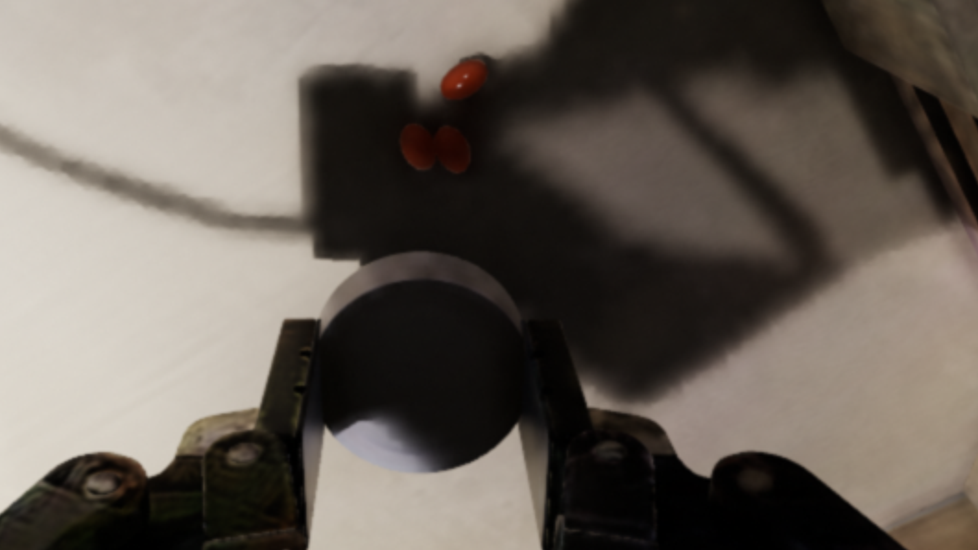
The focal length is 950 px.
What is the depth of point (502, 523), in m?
0.230
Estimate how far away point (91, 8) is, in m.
0.191
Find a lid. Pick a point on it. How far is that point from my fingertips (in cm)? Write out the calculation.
Where the fingertips would meet: pixel (419, 365), depth ≈ 17.8 cm
Lid: pixel (460, 358), depth ≈ 16.7 cm
Forward = object depth − fingertip depth = 16.7 − 17.8 = -1.1 cm
Right of the fingertips ≈ 0.7 cm
Down from the fingertips ≈ -0.4 cm
Straight-line distance = √(forward² + right² + down²) = √((-1.1)² + 0.7² + (-0.4)²) = 1.4 cm
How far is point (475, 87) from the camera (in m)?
0.190
